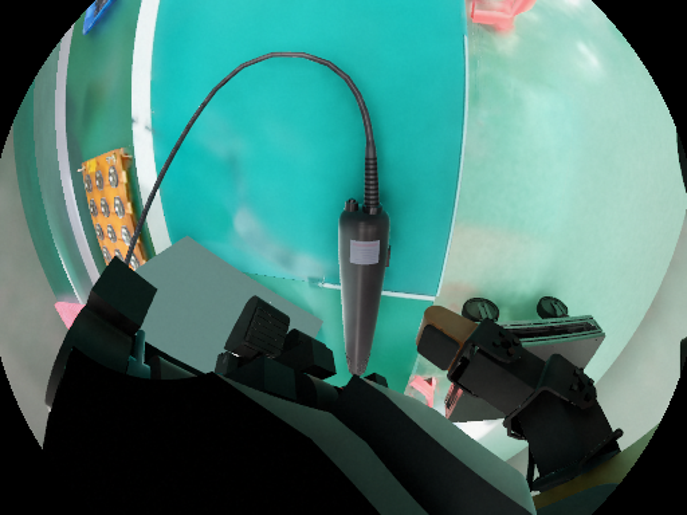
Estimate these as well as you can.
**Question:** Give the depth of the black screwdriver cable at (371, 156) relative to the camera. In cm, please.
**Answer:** 14.1 cm

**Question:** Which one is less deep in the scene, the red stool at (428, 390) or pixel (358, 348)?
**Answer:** Pixel (358, 348)

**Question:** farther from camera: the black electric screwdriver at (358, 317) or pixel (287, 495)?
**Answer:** The black electric screwdriver at (358, 317)

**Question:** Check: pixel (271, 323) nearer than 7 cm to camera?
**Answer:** No

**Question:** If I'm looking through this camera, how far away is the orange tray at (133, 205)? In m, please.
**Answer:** 0.221 m

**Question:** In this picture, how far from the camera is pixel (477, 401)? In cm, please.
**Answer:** 77.5 cm

